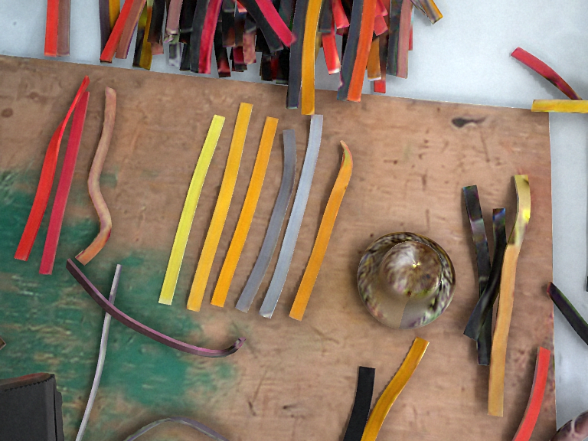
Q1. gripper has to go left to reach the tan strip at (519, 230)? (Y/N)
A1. N

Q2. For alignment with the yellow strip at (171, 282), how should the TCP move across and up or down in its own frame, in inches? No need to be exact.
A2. Aligning the claw with the yellow strip at (171, 282) in the gripper's own frame takes 4 inches to the left and 2 inches down.

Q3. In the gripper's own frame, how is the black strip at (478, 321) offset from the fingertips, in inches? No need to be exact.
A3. The hand-frame displacement from the fingertips to the black strip at (478, 321) is 4 inches to the right, 3 inches down and 9 inches forward.

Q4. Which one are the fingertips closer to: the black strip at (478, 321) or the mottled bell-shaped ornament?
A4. Of the two candidates, the black strip at (478, 321) and the mottled bell-shaped ornament, the one nearest the TCP is the mottled bell-shaped ornament.

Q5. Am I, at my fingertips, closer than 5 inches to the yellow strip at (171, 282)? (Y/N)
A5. N

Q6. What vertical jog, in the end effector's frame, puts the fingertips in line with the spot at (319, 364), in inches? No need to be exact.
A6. For the arm to point straight at the spot at (319, 364), its up/down shift in the gripper's own frame is 4 inches down.

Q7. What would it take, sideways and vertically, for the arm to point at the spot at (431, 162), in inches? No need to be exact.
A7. The gripper is lined up with the spot at (431, 162) once it moves 3 inches to the right and 1 inch up.

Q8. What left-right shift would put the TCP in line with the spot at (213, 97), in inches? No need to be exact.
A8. Centering the tool tip on the spot at (213, 97) calls for a sideways translation of 3 inches to the left.

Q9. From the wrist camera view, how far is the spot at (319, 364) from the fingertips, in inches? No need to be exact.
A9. The Euclidean distance from the gripper fingertips to the spot at (319, 364) is 10 inches.

